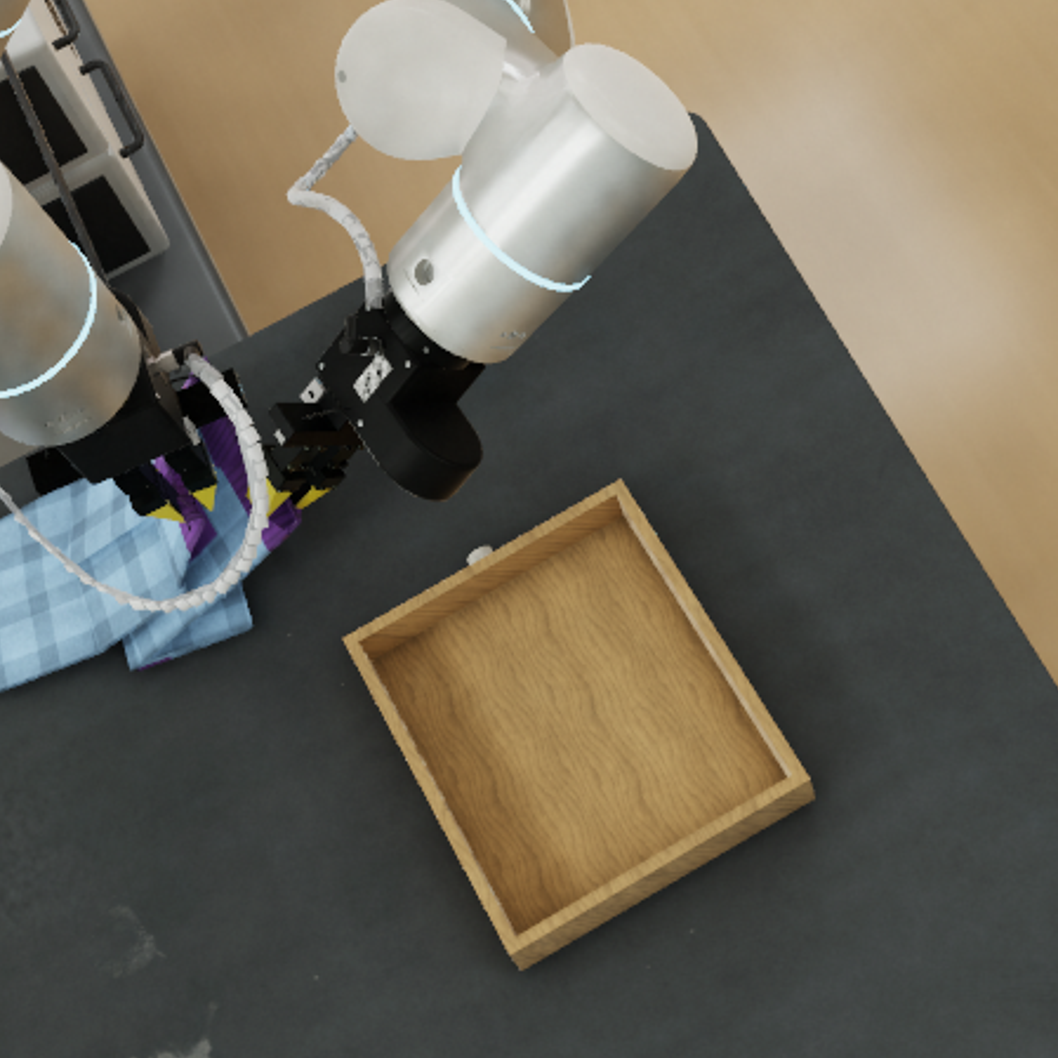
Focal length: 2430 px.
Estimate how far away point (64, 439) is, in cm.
134.9
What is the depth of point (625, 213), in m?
1.396
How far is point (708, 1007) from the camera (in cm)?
145.0
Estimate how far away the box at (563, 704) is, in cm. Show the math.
Real span ≈ 25.2 cm
Edge pixels: (473, 550), (669, 883)
Span in the image = √((669 - 473)² + (883 - 550)²) = 386 px
Depth = focal length · real span / span in the image = 2430 · 25.2 / 386 = 158.6 cm
